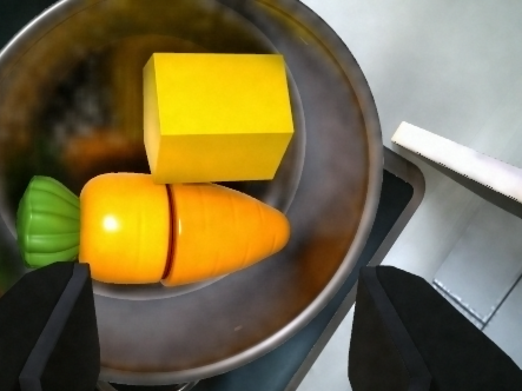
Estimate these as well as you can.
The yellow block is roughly 2 inches across.
